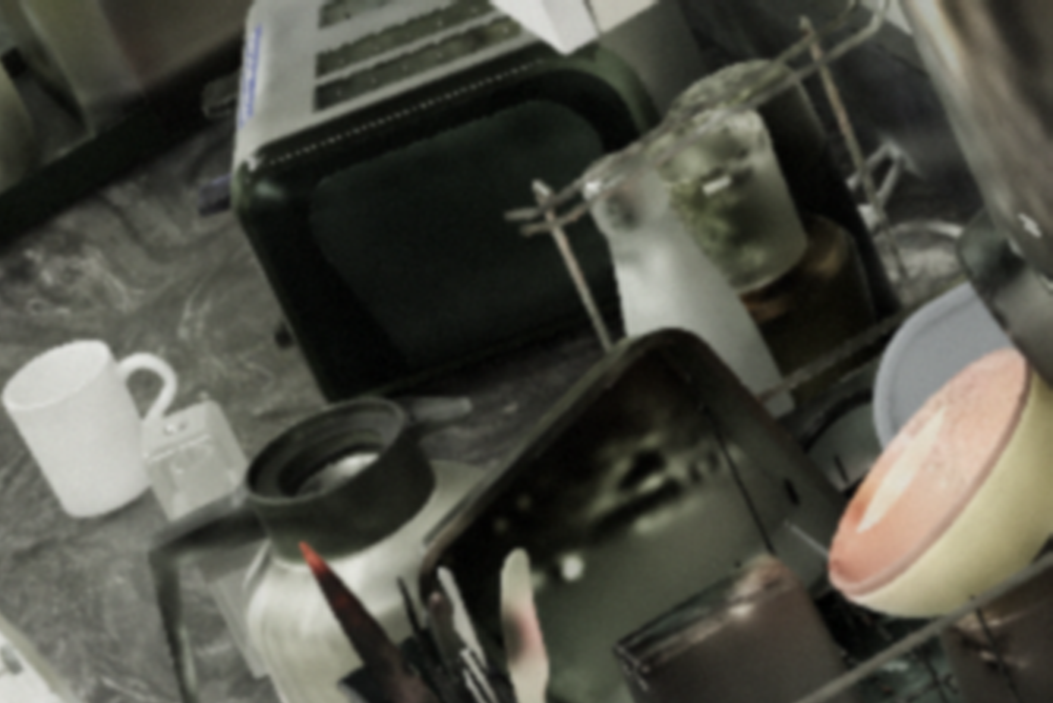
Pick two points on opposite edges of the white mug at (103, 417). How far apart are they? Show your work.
Actual size ~ 9.9 cm
Opposite edges: (35, 457), (176, 376)
Apparent size = sqrt((176 - 35)**2 + (457 - 376)**2) = 163 px
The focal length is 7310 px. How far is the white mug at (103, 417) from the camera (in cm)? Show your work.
Distance = focal length * actual size / apparent size = 7310 * 9.9 / 163 = 444.0 cm
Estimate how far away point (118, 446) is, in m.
4.41
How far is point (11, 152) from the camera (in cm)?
485.5
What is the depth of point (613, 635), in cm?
381.1
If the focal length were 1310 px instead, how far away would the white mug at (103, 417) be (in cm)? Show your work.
Distance = focal length * actual size / apparent size = 1310 * 9.9 / 163 = 79.6 cm
